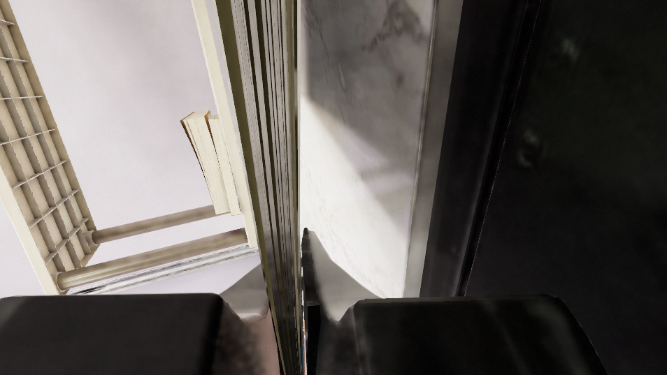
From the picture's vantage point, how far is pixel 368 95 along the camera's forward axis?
0.163 meters

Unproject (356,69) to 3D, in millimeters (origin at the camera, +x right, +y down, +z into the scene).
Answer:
(11, -57, 170)

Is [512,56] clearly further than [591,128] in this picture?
Yes

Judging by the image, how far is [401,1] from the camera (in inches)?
4.74

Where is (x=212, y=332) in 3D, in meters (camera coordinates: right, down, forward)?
(-0.011, 0.013, 0.031)

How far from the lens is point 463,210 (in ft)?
0.442

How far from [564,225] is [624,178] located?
1.7 centimetres

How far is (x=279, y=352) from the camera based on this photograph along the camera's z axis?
68mm

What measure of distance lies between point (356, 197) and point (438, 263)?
0.229ft

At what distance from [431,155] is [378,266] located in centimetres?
9.0

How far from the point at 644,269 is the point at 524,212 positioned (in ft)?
0.088

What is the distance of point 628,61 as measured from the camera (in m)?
0.060

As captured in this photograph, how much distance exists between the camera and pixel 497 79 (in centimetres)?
10.4

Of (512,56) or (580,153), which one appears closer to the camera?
(580,153)

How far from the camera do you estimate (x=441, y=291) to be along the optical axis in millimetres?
164

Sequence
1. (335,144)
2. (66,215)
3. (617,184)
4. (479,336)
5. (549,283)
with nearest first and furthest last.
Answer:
(479,336) → (617,184) → (549,283) → (335,144) → (66,215)

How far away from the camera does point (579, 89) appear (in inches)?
2.69

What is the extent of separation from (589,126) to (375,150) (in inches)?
4.21

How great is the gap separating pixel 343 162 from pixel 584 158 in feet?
0.516

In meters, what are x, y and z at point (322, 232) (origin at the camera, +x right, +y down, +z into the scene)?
(-0.010, 0.043, 0.329)

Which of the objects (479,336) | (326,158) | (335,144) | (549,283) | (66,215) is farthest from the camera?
(66,215)

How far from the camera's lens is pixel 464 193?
0.131 meters
